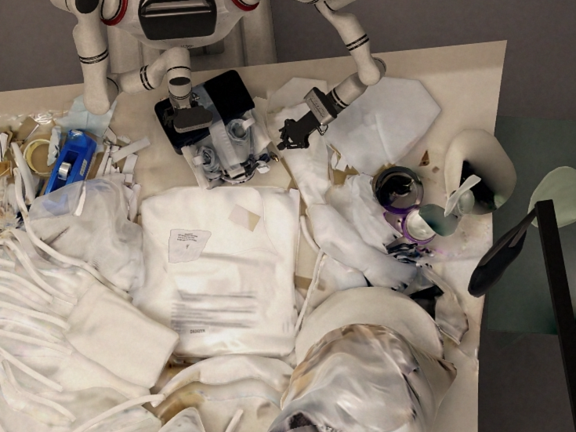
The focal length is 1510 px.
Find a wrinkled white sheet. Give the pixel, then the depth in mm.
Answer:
(346, 198), 3974 mm

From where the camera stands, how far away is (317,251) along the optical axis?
12.960 ft

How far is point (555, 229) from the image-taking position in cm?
274.3

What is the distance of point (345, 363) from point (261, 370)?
0.396m

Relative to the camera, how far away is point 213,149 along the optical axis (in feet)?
12.940

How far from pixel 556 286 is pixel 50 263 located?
5.291 feet

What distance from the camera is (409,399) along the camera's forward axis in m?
3.504

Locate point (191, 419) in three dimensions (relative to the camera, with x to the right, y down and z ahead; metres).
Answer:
(-0.243, 0.513, 3.813)

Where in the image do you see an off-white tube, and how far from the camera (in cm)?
[39,378], 383.7 cm

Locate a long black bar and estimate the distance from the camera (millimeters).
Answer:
[556, 275], 2727 millimeters

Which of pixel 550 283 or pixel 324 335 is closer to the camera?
pixel 550 283

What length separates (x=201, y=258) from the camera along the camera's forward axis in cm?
395.4

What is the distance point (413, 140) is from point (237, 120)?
1.548 ft

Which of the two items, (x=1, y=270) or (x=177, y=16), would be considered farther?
(x=1, y=270)

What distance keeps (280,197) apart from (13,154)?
71.1cm

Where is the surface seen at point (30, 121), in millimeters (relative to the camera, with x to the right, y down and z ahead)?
(-683, -252, 4018)

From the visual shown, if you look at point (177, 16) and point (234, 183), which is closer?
point (177, 16)

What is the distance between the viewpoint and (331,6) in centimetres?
373.2

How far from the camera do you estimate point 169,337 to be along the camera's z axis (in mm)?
3853

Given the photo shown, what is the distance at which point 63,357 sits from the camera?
385.9cm
